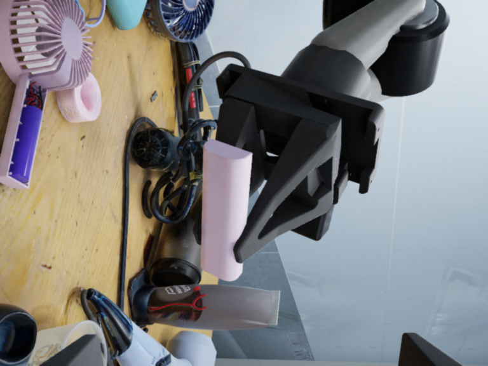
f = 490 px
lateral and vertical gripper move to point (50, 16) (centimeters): left: 13.6 / up: 5.2
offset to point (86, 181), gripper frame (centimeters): left: 14.7 / down: 9.1 / forward: 30.9
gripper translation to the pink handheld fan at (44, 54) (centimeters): left: 15.1 / up: 2.4 / forward: 27.2
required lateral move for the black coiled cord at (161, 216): left
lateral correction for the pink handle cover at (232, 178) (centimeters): left: 0.9
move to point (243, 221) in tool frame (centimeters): left: 0.4 / down: 3.5 / forward: 13.0
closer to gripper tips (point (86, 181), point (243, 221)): point (243, 221)
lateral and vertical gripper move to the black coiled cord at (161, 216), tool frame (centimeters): left: 10.0 / down: 17.0
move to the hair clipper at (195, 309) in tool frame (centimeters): left: 5.6 / down: 23.2 / forward: 31.2
